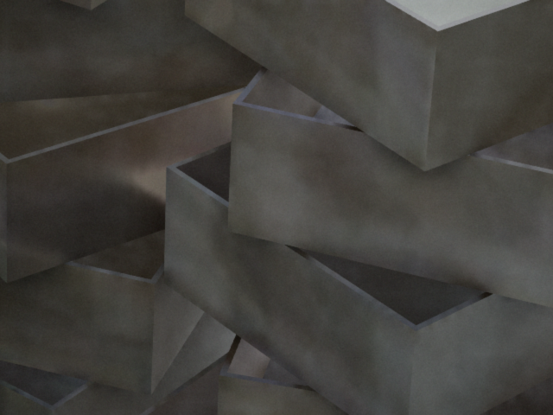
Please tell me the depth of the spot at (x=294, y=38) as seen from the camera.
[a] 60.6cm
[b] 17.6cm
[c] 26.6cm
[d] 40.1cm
[a]
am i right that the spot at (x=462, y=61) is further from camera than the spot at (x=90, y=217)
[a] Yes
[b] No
[b]
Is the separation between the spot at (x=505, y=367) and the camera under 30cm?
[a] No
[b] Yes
[a]
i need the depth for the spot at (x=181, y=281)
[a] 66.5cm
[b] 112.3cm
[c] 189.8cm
[a]
